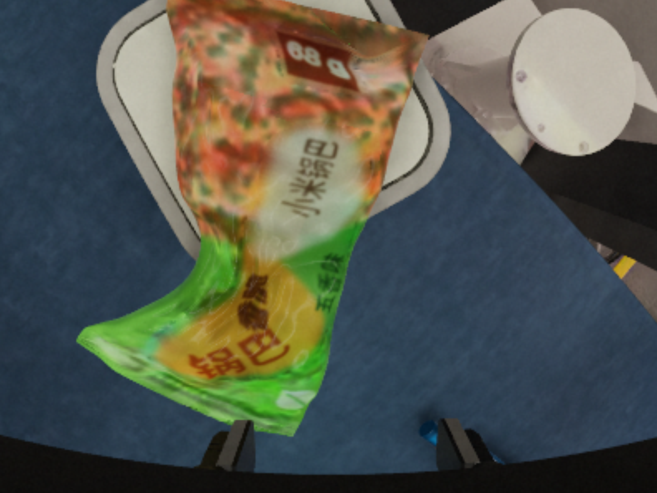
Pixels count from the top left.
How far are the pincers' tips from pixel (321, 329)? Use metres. The gap is 0.05 metres.
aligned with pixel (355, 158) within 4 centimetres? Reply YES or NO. NO
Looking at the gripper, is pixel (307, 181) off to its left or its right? My answer: left.
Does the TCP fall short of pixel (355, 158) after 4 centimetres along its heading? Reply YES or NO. NO
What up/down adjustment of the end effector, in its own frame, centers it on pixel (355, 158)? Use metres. Move the gripper 0.11 metres up.
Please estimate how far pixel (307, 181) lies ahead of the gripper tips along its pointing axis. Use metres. Pixel (307, 181): 0.02 metres.
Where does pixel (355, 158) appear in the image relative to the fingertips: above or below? In the image, pixel (355, 158) is above the fingertips.
